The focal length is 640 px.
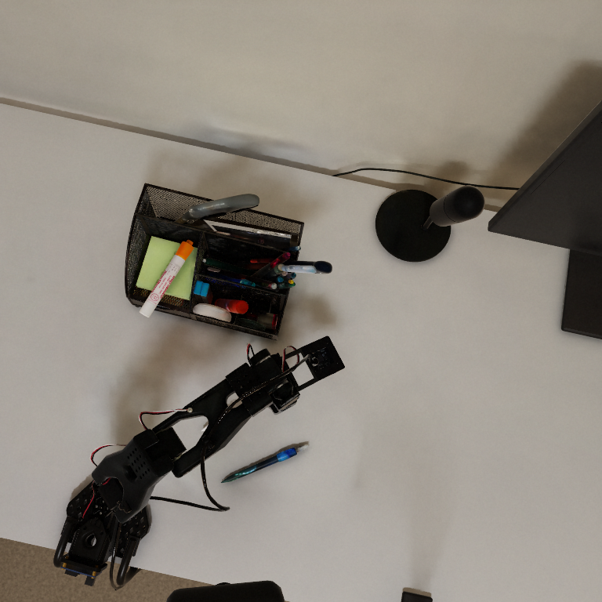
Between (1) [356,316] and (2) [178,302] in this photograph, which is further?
(1) [356,316]

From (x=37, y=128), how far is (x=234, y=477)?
0.610 metres

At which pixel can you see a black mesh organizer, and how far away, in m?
[168,230], 0.869 m

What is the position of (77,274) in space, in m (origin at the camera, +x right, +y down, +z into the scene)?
(-0.327, -0.038, 0.938)

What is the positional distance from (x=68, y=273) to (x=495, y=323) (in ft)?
2.080

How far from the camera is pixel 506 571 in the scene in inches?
34.20

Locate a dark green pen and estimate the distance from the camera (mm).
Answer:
(212, 262), 880 mm

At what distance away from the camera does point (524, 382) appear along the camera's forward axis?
0.932 m

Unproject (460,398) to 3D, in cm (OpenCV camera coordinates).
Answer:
(23.0, 14.1, 92.2)

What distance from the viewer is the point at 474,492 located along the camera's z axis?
89.1 cm

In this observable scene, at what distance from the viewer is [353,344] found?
3.063 feet

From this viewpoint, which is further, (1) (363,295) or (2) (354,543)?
(1) (363,295)

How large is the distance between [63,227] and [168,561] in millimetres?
501

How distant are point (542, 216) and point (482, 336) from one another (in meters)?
0.225

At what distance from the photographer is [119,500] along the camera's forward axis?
0.735 meters

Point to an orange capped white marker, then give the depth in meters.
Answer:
(147, 305), 0.853 meters

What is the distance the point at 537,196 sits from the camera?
74.1 centimetres

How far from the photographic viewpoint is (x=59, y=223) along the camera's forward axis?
0.956 m

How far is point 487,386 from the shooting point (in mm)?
928
